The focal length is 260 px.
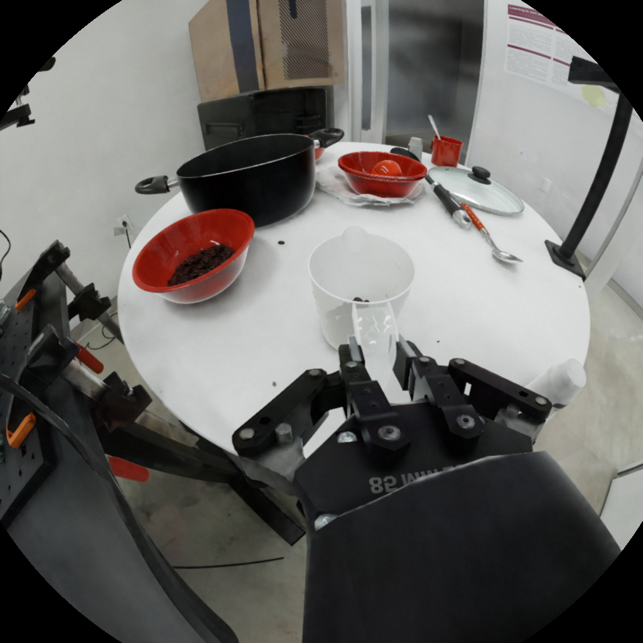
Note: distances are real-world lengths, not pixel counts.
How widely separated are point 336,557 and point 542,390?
224mm

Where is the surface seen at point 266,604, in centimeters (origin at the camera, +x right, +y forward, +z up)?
(-18.0, 47.6, -92.9)

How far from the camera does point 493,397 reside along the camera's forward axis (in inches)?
3.74

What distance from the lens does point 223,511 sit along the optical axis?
693 mm

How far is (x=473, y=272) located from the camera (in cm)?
30.5

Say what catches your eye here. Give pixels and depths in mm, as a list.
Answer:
- metal spoon (495, 251): 332 mm
- red bowl (203, 224): 329 mm
- red mug (446, 147): 520 mm
- translucent measuring cup (379, 275): 239 mm
- black cooking pot (270, 189): 329 mm

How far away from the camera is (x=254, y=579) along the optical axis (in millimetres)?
537

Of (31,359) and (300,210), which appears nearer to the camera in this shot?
(31,359)

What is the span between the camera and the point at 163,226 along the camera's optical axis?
42.4 cm

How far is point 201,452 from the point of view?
1.787 feet

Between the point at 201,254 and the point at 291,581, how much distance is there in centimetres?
95.9

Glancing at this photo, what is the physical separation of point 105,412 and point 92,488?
85 mm

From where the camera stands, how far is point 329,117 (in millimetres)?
905

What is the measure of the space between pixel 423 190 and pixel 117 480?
1430 millimetres

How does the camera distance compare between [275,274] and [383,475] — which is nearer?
[383,475]

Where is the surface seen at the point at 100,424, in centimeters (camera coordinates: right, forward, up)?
(-19.1, 15.5, -8.9)

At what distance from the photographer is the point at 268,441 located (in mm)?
82

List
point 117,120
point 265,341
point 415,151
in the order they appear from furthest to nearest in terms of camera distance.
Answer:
point 117,120, point 415,151, point 265,341
